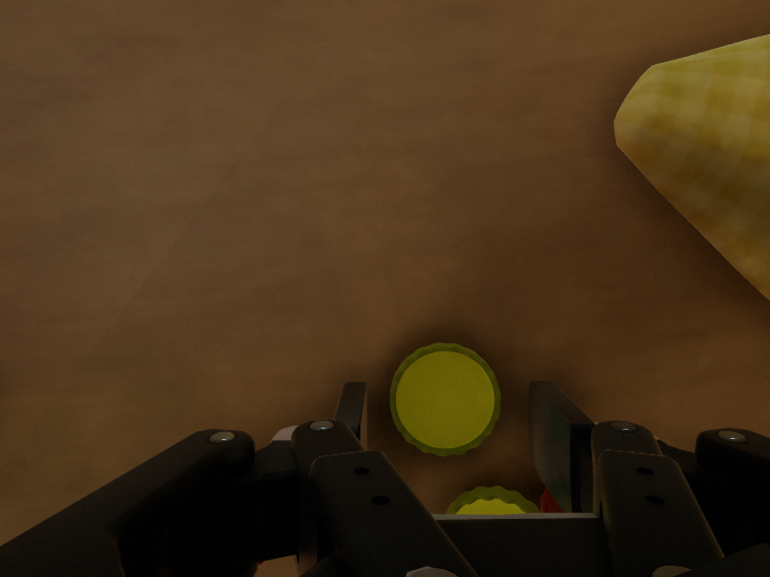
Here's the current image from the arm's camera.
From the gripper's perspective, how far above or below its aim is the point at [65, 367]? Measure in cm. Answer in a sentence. To bring the jaws onto the point at [65, 367] vertically in the wrist view, the gripper should travel 1.2 cm up.
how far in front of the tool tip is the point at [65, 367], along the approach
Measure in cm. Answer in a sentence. The approach depth from the fingertips to the point at [65, 367] is about 0.8 cm.
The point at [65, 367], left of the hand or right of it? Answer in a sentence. With the gripper as reference, the point at [65, 367] sits to the left.
